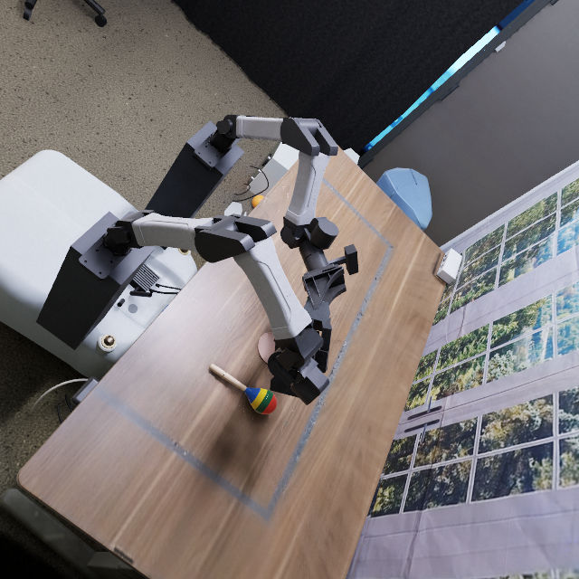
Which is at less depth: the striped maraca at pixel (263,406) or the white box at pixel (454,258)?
The striped maraca
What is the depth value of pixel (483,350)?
1.35 metres
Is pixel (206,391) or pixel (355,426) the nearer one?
Pixel (206,391)
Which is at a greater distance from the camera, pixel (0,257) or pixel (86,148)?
Pixel (86,148)
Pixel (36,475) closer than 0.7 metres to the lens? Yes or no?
No
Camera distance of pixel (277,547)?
1.08 metres
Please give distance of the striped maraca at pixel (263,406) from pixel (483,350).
0.64 metres
